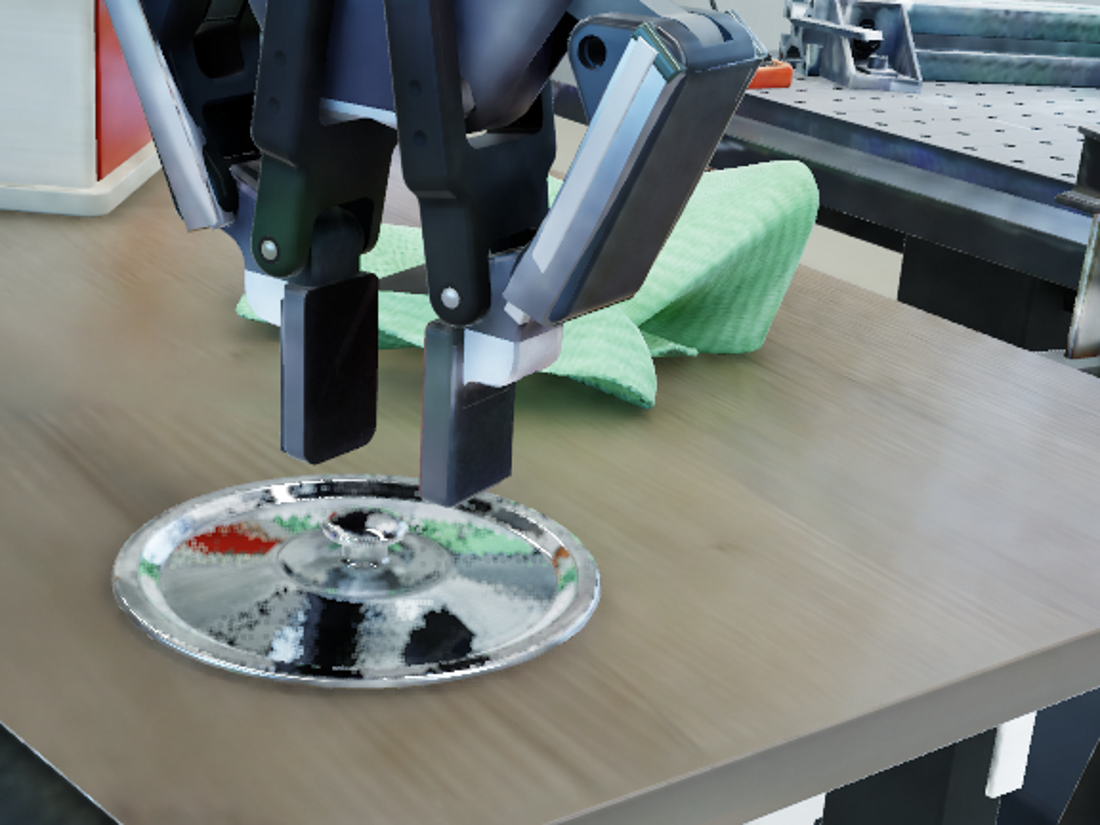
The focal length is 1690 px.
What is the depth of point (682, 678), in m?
0.323
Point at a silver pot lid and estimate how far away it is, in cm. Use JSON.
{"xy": [249, 608], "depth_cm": 32.7}
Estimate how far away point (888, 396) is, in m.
0.498
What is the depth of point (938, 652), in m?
0.345
